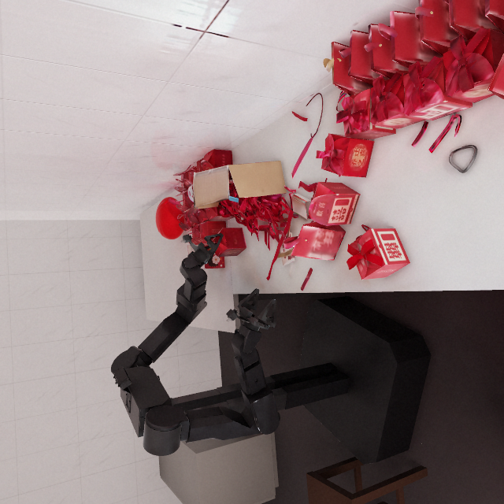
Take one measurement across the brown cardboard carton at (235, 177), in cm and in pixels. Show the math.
True size: about 11.4 cm
Edge pixels: (233, 164), (239, 197)
Size in pixels = sqrt((239 - 233)^2 + (197 - 164)^2) = 34 px
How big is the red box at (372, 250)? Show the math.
True size: about 14.3 cm
Edge pixels: (346, 262), (399, 240)
Size in pixels = sqrt((399 - 346)^2 + (262 - 240)^2) = 57 px
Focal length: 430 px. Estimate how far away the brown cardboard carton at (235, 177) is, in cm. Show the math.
Distance = focal length * true size / size in pixels = 430 * 11.4 / 34 = 144.2 cm
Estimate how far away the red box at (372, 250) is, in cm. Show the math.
Distance = focal length * true size / size in pixels = 430 * 14.3 / 57 = 107.9 cm
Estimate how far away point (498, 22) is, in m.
0.77
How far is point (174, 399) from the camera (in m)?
1.70
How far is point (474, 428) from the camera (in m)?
1.73
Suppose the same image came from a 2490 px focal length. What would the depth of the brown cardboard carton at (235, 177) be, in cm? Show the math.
Distance = focal length * true size / size in pixels = 2490 * 11.4 / 34 = 834.9 cm
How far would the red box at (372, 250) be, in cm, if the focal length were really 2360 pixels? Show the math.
Distance = focal length * true size / size in pixels = 2360 * 14.3 / 57 = 592.1 cm
